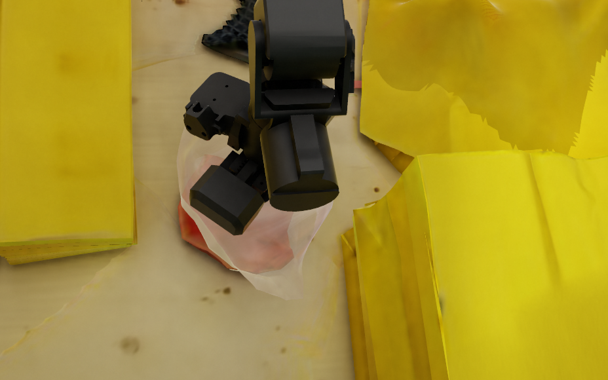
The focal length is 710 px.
How far off is the surface at x=176, y=235 from whoever took this picture?
The depth is 761 millimeters.
If you stretched a string from the surface at x=165, y=47 straight to the surface at x=408, y=23, how long would it be?
Approximately 284 millimeters.
distance from the surface at x=176, y=235 to the surface at x=451, y=176?
Around 307 millimeters.
What's the range from the camera to the surface at x=165, y=47?
The surface at x=165, y=47 sits about 823 millimeters away.
Does the surface at x=451, y=176 appear deeper in the image than the surface at x=86, y=268? Yes or no?
No
How far is the surface at x=159, y=339 from where the picture was taken?
Depth: 725 millimeters.
From this vantage point, how far off is the surface at x=341, y=357?
757 millimeters from the camera.
what is distance of the surface at x=408, y=23 to the camera
Depth: 822 millimeters.
